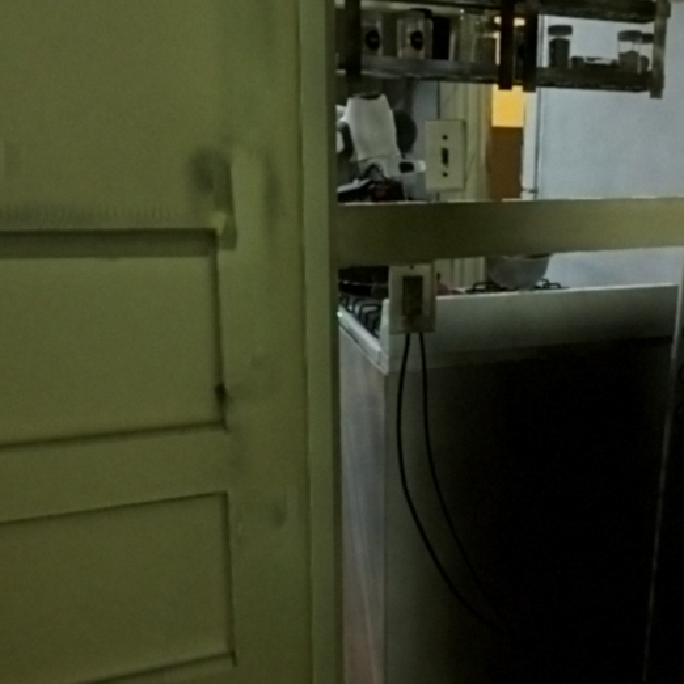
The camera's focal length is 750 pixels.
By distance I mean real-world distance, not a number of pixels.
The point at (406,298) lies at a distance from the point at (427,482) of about 0.370 meters.
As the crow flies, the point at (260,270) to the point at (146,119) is 0.238 meters.
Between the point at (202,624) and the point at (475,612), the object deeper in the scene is the point at (475,612).
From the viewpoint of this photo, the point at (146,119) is 0.964 meters away.
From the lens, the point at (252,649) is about 1.182 meters away.
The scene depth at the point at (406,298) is 1.266 meters.
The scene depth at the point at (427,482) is 1.410 meters.
